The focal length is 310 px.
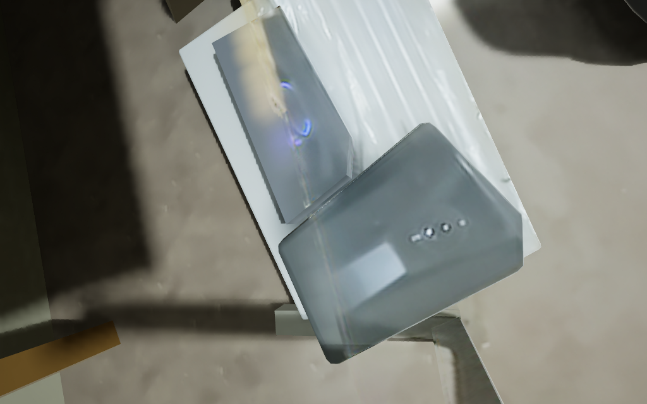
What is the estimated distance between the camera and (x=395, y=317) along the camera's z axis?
10.17 inches

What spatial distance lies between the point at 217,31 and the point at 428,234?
369mm

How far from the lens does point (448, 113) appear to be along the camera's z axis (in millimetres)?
324

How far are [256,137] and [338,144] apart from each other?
0.10 m

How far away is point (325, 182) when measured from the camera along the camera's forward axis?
32.6cm

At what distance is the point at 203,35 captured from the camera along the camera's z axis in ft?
1.35

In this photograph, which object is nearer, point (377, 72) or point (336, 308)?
point (336, 308)

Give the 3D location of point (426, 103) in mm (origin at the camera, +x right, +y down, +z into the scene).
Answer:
(110, -106, 331)

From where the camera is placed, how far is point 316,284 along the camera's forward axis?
27.8 cm

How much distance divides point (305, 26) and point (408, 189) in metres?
0.25

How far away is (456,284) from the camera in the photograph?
0.811 ft

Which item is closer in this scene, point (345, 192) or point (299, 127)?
point (345, 192)

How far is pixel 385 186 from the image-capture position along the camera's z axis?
26.5cm

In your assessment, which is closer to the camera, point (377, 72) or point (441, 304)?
point (441, 304)

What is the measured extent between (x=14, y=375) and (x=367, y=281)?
1.462 ft

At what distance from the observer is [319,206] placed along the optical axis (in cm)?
35.8

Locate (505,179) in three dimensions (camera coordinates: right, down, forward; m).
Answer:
(0.181, -0.022, 0.307)
